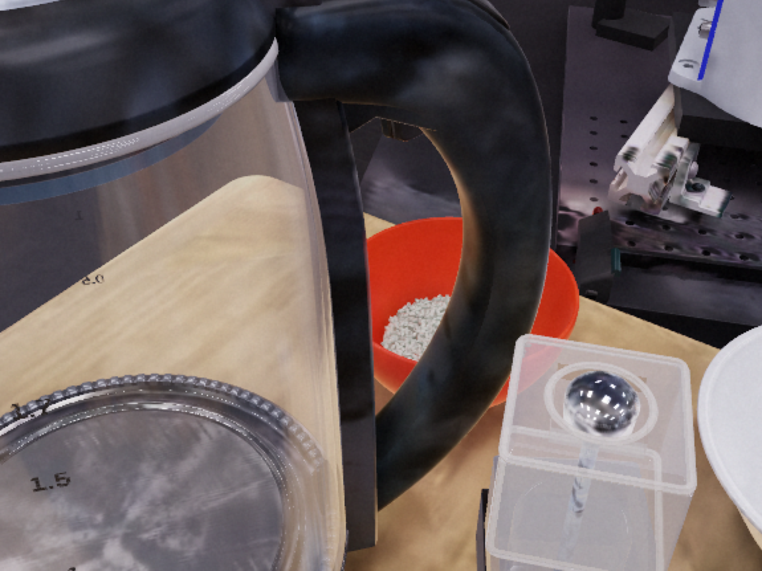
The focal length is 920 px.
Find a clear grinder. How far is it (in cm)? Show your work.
Location: (573, 474)
Edges: (498, 451), (696, 483)
Apparent size = sqrt((696 - 498)^2 + (483 - 451)^2) = 201 px
True size ≈ 4.4 cm
Distance from the camera = focal length * true size / apparent size = 920 * 4.4 / 201 = 20.1 cm
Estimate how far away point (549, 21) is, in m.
1.009
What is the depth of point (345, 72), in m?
0.219
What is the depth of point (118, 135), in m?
0.170
